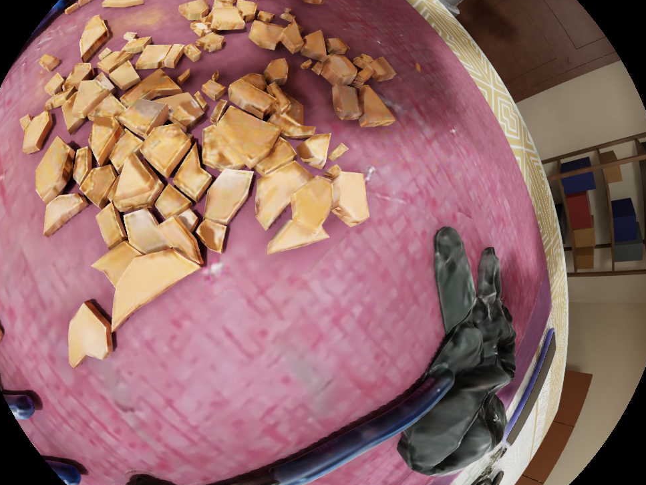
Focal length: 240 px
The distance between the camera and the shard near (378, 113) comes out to 10.1 cm.
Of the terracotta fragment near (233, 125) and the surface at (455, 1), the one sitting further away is the surface at (455, 1).
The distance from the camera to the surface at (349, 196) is 8.9 cm.
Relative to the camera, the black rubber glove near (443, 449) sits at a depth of 8.1 cm.
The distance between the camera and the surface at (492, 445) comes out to 7.9 cm.
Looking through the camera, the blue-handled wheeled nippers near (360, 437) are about 7.9 cm away.
